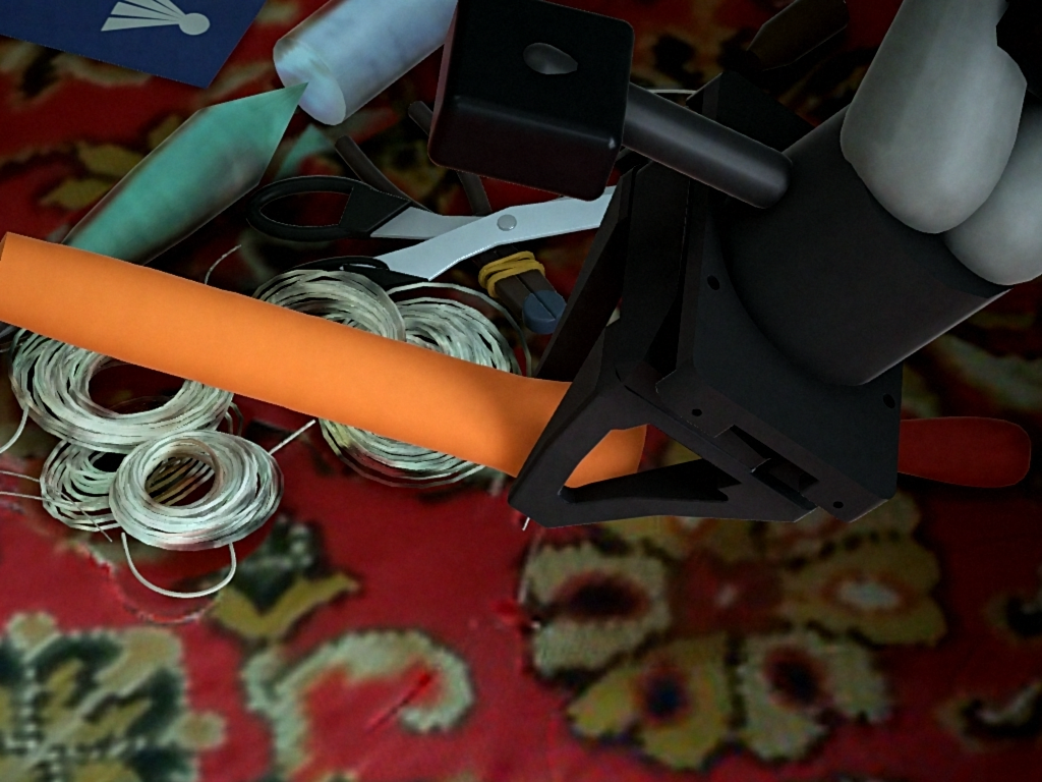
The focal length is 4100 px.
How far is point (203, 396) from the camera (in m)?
1.18
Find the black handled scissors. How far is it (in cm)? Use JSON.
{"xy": [470, 239], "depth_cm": 120.8}
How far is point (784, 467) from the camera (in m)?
0.98
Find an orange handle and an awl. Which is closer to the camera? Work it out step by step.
Orange handle: pixel (167, 319), depth ≈ 100.5 cm
Awl: pixel (806, 32), depth ≈ 125.9 cm
Comparison: 100.5 < 125.9
Answer: orange handle
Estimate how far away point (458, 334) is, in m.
1.19
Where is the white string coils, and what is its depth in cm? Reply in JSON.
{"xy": [126, 489], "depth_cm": 113.9}
